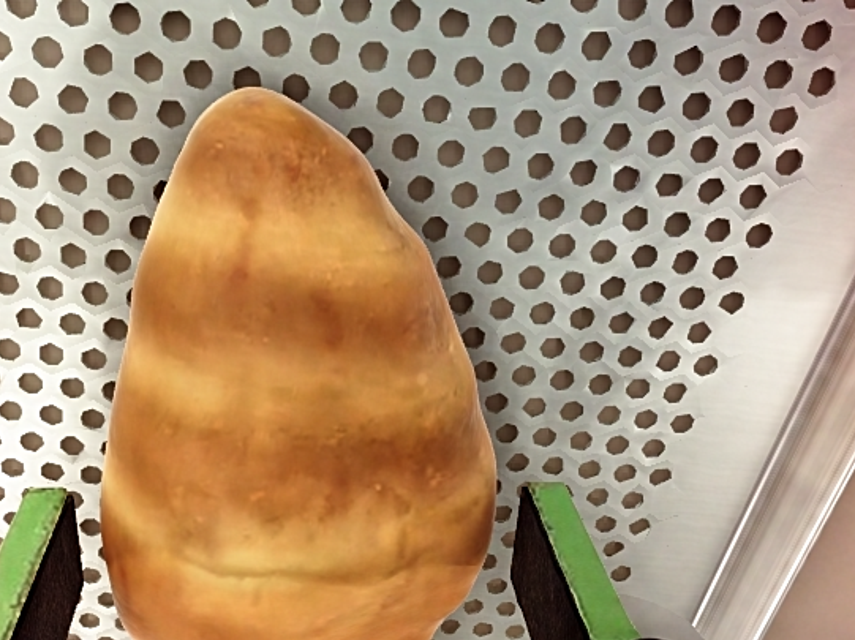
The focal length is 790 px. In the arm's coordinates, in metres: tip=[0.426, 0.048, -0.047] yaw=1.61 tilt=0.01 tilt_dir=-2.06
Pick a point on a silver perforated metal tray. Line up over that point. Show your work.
Silver perforated metal tray: at (816, 271)
Going straight down, the gripper lands at: (298, 464)
Offset right in the image ≈ 0.099 m
Offset up in the image ≈ 0.044 m
Image right, in the arm's axes = (cos(yaw), sin(yaw)) = (cos(1.61), sin(1.61)) = (-0.039, 0.999)
Image up, in the arm's axes = (-sin(yaw), cos(yaw)) = (-0.999, -0.039)
Move = offset right × image right + offset up × image up = 0.099 × (-0.039, 0.999) + 0.044 × (-0.999, -0.039) = (-0.048, 0.097) m
Goal = tip + move = (0.426, 0.048) + (-0.048, 0.097) = (0.378, 0.145) m
Length of the move = √((-0.048)² + 0.097²) = 0.108 m
Lined up before moving (within 0.02 m)? 0.108 ≥ 0.02, so no
